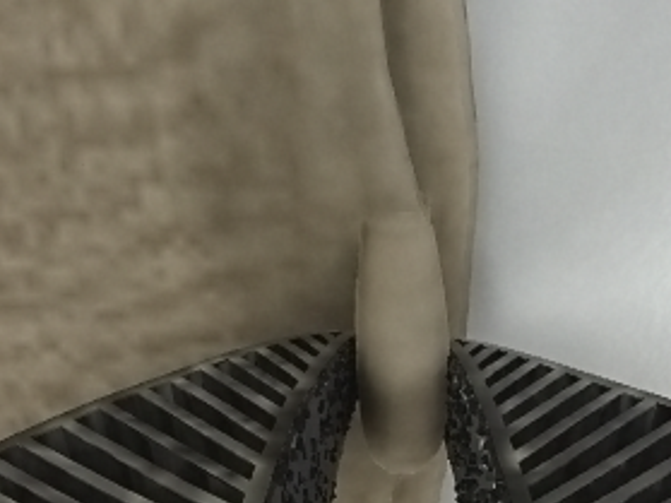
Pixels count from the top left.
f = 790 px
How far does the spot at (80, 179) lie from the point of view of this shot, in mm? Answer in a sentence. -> In camera coordinates, the spot at (80, 179) has a depth of 85 mm.
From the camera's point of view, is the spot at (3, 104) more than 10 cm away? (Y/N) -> N
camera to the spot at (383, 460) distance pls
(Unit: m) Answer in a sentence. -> Relative to the camera, the spot at (383, 460) sits at a depth of 0.089 m.
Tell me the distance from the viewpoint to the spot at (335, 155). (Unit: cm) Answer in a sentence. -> Relative to the camera, the spot at (335, 155) sits at a depth of 8.3 cm.
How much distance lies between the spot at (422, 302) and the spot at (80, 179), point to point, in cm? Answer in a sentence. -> distance from the spot at (422, 302) to the spot at (80, 179) is roughly 3.9 cm
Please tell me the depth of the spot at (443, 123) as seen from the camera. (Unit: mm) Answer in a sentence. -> Measured from the camera, the spot at (443, 123) is 90 mm away.
